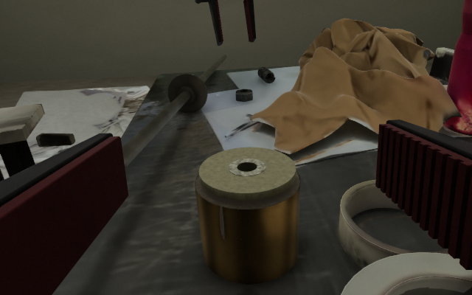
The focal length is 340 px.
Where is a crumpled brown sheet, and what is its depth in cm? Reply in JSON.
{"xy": [377, 94], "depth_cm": 49.7}
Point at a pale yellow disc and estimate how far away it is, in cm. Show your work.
Pixel: (242, 175)
Endpoints: (198, 176), (296, 170)
Span in the image = √((296 - 198)² + (176 - 170)²) = 98 px
Physical span ≈ 6.6 cm
Distance = focal length × physical span / span in the image = 340 × 6.6 / 98 = 22.9 cm
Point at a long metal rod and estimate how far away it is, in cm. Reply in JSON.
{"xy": [187, 92], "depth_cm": 55.1}
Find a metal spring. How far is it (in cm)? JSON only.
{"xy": [265, 72], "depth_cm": 71.4}
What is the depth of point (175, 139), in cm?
47.7
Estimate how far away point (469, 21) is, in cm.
39.9
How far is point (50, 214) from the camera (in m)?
0.069
